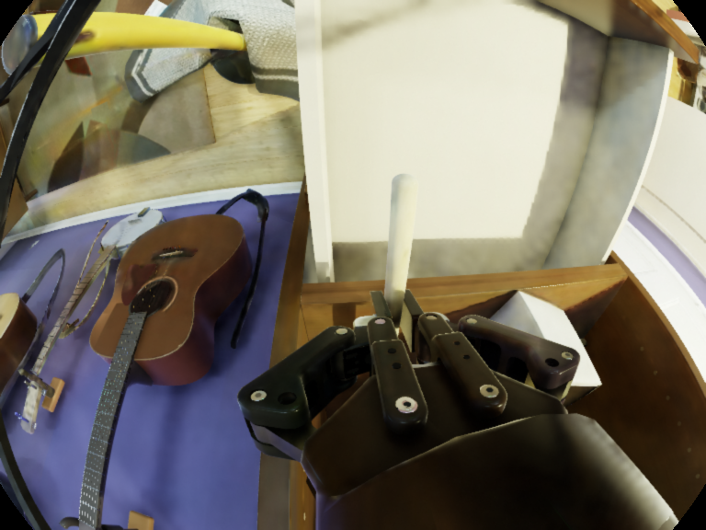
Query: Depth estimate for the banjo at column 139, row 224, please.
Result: ~879 mm
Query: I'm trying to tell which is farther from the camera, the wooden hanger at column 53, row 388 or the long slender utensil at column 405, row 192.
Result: The wooden hanger
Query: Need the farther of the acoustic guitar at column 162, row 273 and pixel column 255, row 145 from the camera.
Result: Pixel column 255, row 145
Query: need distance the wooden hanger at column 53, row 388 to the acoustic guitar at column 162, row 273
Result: ~508 mm
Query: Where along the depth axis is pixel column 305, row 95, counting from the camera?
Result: ~136 mm
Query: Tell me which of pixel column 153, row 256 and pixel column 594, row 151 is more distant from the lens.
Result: Pixel column 153, row 256
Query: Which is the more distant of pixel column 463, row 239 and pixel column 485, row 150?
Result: Pixel column 463, row 239
